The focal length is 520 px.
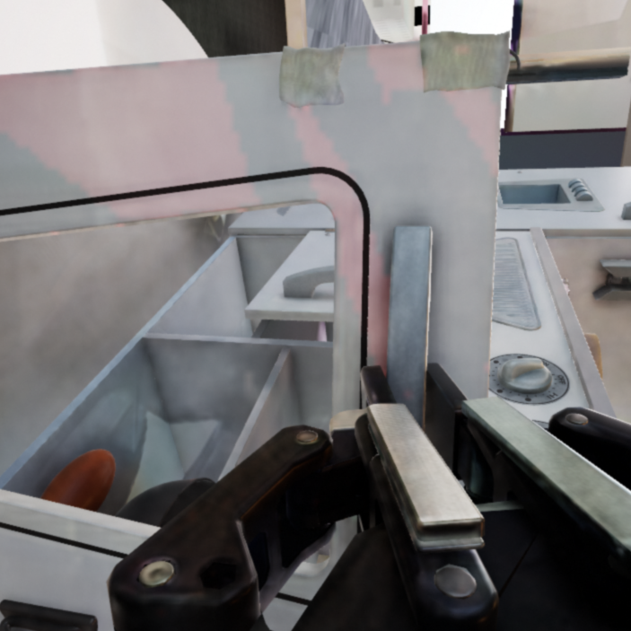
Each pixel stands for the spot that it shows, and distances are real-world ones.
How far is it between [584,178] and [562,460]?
762mm

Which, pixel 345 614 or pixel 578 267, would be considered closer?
pixel 345 614

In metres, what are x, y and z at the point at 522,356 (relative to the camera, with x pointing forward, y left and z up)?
(0.383, -0.155, -0.031)

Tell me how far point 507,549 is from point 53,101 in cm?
22.7

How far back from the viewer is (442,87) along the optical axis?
0.581ft

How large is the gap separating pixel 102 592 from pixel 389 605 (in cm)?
19.9

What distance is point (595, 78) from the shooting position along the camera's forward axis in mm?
1698

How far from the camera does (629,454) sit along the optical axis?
110 mm

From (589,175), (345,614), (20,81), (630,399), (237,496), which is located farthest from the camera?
(589,175)

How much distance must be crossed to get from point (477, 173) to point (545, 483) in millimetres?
120

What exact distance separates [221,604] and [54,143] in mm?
202

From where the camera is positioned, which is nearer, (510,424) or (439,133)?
(510,424)

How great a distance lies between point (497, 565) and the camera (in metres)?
0.082

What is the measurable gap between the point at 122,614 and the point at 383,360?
0.127 metres

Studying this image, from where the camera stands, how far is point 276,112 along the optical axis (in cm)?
19.2

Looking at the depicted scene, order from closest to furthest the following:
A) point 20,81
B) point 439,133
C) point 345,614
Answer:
point 345,614
point 439,133
point 20,81

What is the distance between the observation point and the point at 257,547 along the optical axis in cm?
10.5

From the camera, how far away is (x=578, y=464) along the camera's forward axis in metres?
0.089

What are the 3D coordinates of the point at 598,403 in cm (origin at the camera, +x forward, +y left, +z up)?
(32.5, -18.1, -5.6)

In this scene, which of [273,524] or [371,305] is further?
[371,305]

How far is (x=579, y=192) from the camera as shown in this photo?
2.183 feet

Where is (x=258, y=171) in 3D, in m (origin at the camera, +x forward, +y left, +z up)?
(0.195, 0.021, 0.054)

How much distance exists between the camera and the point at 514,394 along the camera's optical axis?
347 mm
